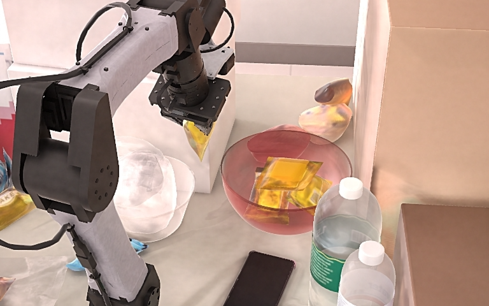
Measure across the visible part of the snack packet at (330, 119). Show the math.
True size ~ 8.7 cm
Opposite edges: (306, 110), (347, 126)
Apparent size = sqrt((347 - 306)**2 + (126 - 110)**2) = 44 px
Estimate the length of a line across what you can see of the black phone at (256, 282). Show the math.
True size ~ 7.8 cm
Opposite edges: (238, 274), (283, 294)
Apparent size = sqrt((283 - 238)**2 + (294 - 274)**2) = 49 px
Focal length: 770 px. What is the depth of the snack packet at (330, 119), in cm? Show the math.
Distance from the camera = focal length * true size / apparent size = 770 * 8.7 / 44 = 152.2 cm
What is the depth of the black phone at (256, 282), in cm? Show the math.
Distance from the camera = focal length * true size / apparent size = 770 * 7.8 / 49 = 122.6 cm
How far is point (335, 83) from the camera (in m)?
1.514
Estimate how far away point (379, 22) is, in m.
1.083
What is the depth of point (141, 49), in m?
0.844
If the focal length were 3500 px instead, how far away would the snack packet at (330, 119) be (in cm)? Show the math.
Distance from the camera = focal length * true size / apparent size = 3500 * 8.7 / 44 = 692.0 cm
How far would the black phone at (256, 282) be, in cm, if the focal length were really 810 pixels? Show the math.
Distance from the camera = focal length * true size / apparent size = 810 * 7.8 / 49 = 128.9 cm
